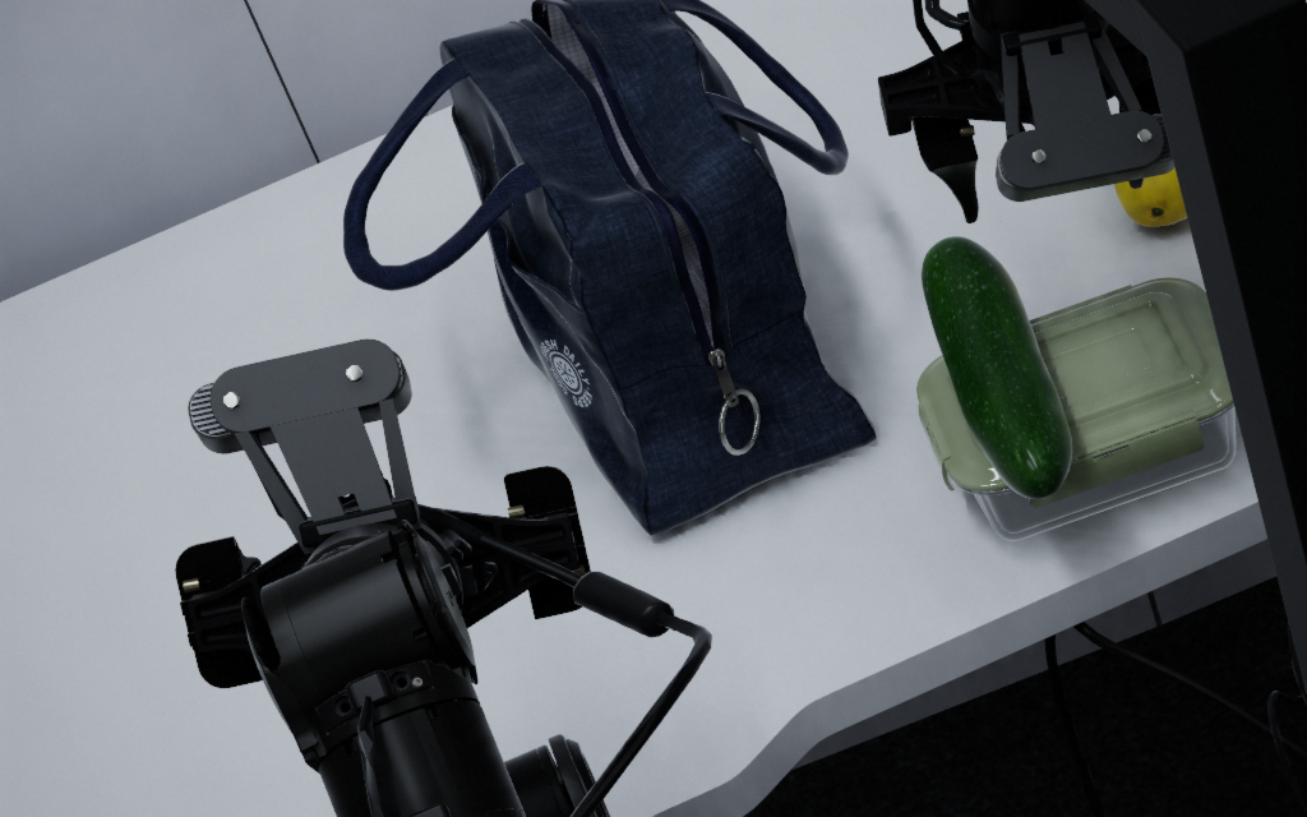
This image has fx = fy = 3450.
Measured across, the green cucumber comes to 0.04 m.
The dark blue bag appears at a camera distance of 1.58 m.
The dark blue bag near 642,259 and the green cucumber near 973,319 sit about 0.15 m from each other.
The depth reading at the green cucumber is 1.58 m.
